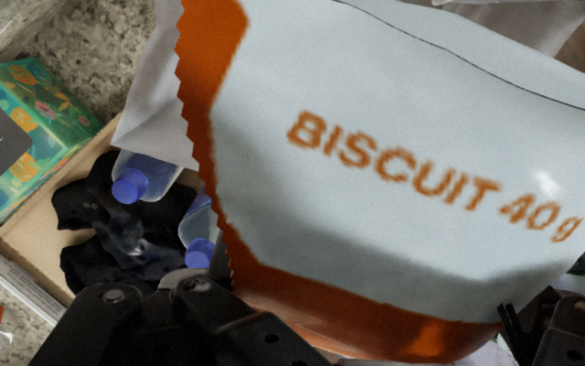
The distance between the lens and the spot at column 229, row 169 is 10.5 centimeters.
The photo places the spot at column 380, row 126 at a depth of 9.2 centimeters.
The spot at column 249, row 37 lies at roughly 9.6 centimeters from the camera.
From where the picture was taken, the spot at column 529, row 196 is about 9.0 centimeters away.
